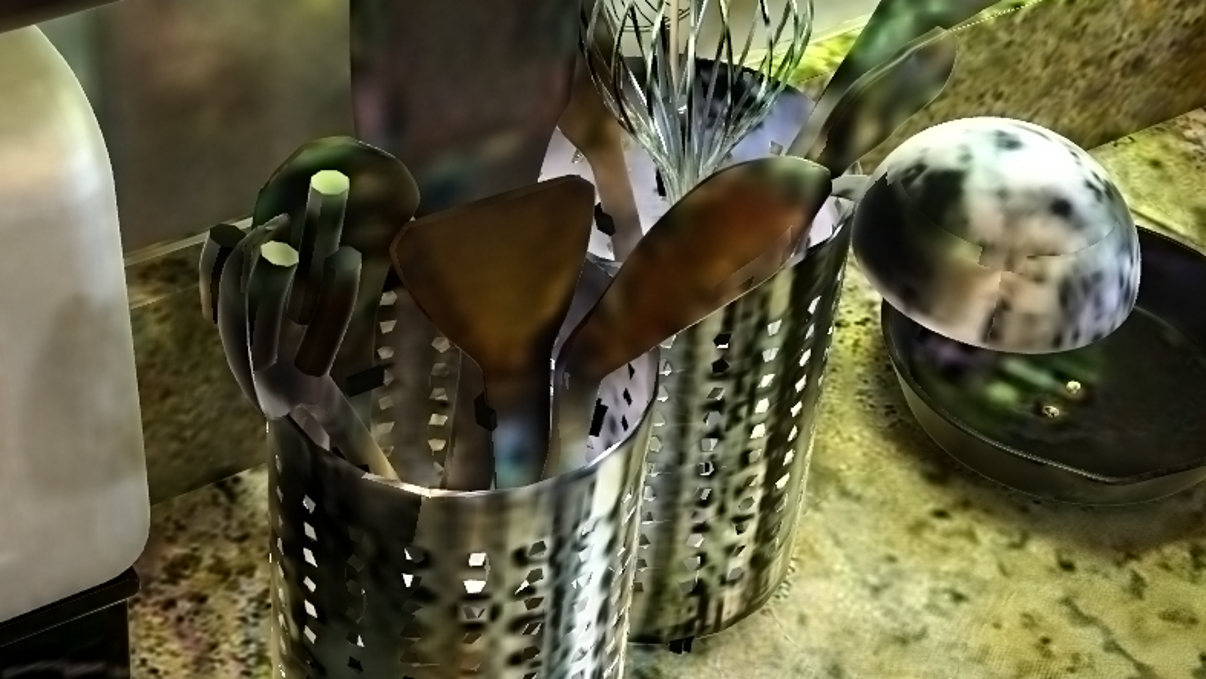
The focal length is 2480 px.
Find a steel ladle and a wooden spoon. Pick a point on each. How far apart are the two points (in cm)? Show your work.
Steel ladle: at (1012, 252), depth ≈ 71.7 cm
Wooden spoon: at (685, 278), depth ≈ 74.7 cm
Offset across the image ≈ 9.1 cm
Depth offset = 74.7 - 71.7 = 3.0 cm
Distance = √(offset across the image² + depth offset²) = √(9.1² + 3.0²) = 9.6 cm
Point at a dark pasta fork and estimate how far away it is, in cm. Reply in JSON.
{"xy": [265, 324], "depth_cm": 60.8}
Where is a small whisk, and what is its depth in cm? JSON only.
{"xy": [710, 166], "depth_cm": 78.7}
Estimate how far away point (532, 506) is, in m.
0.71
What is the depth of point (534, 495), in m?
0.71
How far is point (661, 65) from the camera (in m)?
0.86
